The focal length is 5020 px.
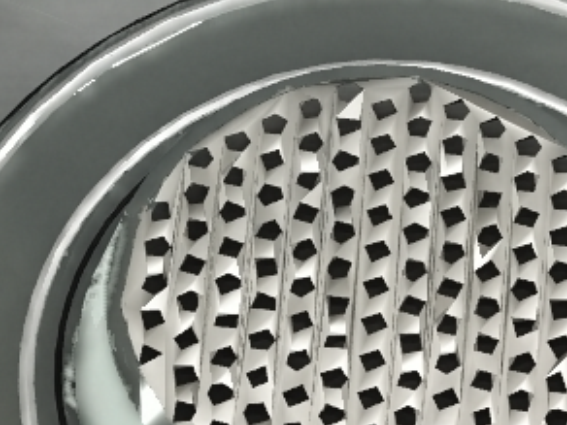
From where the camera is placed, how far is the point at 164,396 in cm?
56.3

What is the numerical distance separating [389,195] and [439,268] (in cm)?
1.2

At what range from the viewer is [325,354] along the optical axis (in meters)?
0.565

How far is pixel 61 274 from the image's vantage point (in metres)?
0.592

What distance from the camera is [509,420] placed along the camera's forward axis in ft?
1.834

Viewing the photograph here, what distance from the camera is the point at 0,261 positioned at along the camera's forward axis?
59.4cm

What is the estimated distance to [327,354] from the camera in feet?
1.852

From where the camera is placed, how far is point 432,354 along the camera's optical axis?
564 mm

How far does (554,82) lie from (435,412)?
60 millimetres

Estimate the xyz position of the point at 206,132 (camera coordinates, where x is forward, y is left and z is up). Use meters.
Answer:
(0.581, 0.009, 0.009)

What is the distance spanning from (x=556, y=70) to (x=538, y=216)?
0.037 metres

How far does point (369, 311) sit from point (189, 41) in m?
0.057

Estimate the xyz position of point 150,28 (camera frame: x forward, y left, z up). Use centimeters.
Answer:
(60.8, 1.6, 2.2)

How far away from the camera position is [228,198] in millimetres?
576

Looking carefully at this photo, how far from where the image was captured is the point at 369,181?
57.6 centimetres

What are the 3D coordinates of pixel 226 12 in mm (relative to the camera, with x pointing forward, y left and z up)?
(611, 7, 24)
